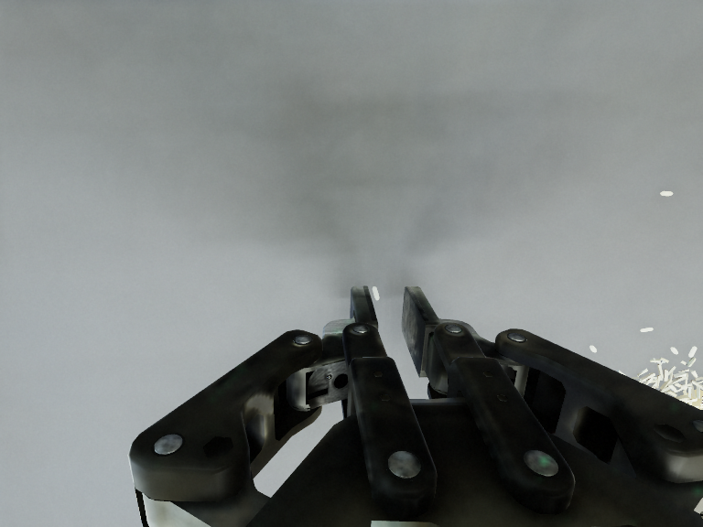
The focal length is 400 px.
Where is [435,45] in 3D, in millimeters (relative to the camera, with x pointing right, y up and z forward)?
(33, 85, 157)

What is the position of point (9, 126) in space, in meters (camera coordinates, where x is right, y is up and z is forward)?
(-0.131, 0.052, 0.154)

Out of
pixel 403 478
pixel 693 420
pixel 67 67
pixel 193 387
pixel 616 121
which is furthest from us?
pixel 193 387

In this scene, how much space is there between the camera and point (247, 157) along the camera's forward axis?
0.539 feet

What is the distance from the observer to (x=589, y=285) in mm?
195

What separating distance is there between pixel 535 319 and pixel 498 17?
0.135 meters

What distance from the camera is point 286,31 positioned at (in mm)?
151

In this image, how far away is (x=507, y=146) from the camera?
0.562 feet

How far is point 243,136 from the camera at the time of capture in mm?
162

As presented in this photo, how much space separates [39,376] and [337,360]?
0.515 ft

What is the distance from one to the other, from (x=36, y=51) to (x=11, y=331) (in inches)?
4.66

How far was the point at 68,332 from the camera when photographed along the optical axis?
0.182 metres

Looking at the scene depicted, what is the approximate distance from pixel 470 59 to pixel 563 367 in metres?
0.120

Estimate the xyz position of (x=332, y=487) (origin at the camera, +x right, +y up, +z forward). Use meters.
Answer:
(-0.003, -0.042, 0.075)

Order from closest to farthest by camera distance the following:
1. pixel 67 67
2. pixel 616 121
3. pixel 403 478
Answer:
pixel 403 478
pixel 67 67
pixel 616 121

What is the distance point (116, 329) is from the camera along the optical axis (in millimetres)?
183

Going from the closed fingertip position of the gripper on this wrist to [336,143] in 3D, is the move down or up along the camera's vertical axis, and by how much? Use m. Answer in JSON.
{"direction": "up", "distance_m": 0.067}

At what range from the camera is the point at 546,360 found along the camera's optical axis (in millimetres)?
115

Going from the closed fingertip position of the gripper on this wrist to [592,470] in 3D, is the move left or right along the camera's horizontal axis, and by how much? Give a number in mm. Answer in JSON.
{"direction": "right", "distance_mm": 34}

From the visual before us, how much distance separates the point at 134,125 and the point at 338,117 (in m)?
0.080

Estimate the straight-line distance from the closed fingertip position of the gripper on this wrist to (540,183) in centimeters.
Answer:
8.7

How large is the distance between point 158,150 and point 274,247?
0.196 ft

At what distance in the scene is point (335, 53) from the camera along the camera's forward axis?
155 mm

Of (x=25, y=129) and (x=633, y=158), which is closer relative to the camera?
(x=25, y=129)

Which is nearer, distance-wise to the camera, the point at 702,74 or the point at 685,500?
the point at 685,500

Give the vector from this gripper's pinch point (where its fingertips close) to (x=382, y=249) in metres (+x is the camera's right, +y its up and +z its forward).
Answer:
(-0.001, 0.024, 0.008)

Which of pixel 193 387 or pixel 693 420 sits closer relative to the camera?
pixel 693 420
